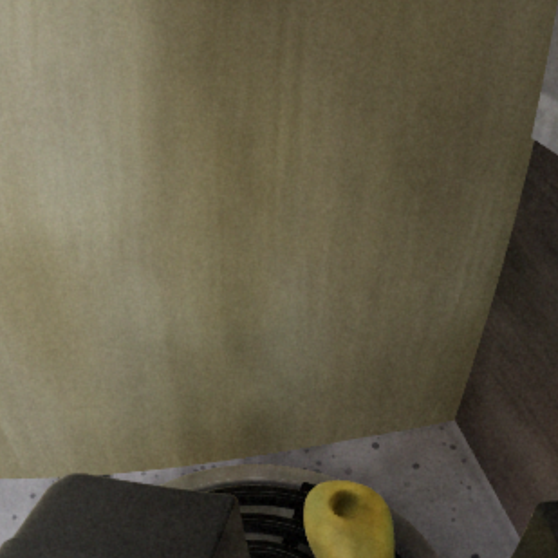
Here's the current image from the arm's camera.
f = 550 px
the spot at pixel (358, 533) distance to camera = 14.7 cm
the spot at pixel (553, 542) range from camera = 4.1 cm
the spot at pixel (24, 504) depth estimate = 19.0 cm
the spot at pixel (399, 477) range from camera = 20.9 cm
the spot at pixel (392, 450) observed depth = 22.1 cm
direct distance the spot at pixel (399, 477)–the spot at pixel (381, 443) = 1.9 cm
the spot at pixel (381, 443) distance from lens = 22.5 cm
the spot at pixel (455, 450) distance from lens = 22.0 cm
